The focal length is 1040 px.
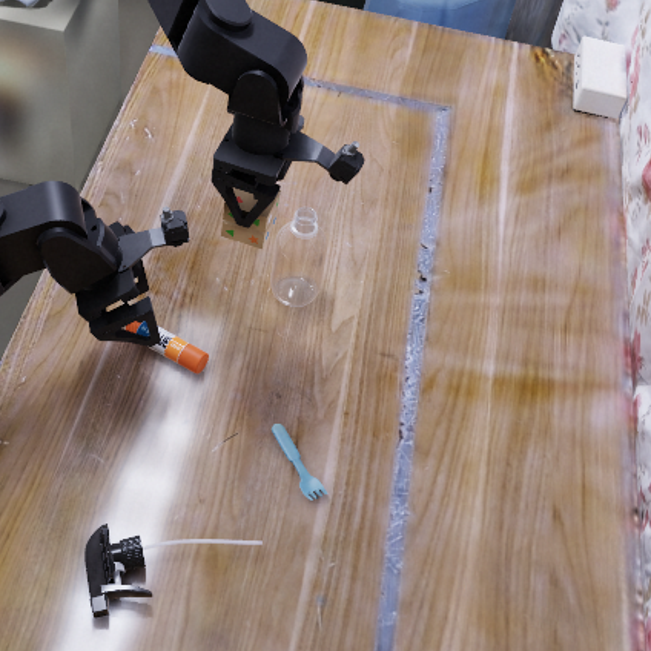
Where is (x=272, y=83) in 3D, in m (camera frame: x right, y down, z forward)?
(-0.048, -0.219, 0.934)

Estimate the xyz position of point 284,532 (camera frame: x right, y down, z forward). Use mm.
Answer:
(-43, 217, 1093)

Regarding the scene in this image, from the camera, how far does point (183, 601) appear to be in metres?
1.031

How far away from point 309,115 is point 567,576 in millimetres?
768

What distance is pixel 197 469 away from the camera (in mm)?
1127

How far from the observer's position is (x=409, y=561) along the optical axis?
42.89 inches

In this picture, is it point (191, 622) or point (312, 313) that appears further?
point (312, 313)

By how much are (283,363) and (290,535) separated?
0.225 meters

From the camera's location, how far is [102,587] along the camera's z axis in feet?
3.298

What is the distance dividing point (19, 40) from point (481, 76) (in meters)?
1.117

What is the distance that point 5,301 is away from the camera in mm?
2336

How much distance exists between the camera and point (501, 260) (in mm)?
1387

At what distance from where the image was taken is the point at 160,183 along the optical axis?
1399mm

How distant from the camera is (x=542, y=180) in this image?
1501 millimetres

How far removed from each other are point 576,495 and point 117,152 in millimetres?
758

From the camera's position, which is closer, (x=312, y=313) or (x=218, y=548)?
(x=218, y=548)

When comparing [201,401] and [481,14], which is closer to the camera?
[201,401]
